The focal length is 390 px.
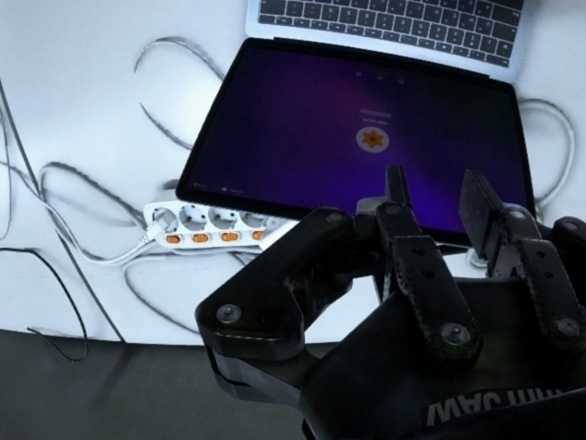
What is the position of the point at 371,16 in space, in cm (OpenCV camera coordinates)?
(7.4, -20.9, 35.8)

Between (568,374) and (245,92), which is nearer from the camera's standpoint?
(568,374)

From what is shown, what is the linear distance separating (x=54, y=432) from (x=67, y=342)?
0.26 meters

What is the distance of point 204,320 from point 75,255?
2.225 feet

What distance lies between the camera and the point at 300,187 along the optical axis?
12.11 inches

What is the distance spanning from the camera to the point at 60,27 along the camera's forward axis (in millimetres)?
430

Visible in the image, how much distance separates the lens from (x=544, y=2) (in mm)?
313

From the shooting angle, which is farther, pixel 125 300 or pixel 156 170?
pixel 125 300

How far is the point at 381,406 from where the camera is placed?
63 millimetres

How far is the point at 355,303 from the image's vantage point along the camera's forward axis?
573 mm

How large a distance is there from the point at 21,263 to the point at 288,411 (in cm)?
62.2

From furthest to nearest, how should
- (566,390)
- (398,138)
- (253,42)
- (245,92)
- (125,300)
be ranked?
(125,300), (253,42), (245,92), (398,138), (566,390)

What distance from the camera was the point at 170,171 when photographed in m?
0.51

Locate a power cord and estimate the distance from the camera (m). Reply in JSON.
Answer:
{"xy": [140, 225], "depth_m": 0.545}

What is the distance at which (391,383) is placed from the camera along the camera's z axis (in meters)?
0.07

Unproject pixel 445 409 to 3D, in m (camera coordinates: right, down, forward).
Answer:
(0.026, 0.034, 0.060)

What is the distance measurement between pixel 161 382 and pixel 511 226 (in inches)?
26.44

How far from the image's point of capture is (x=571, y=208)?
42.9 centimetres
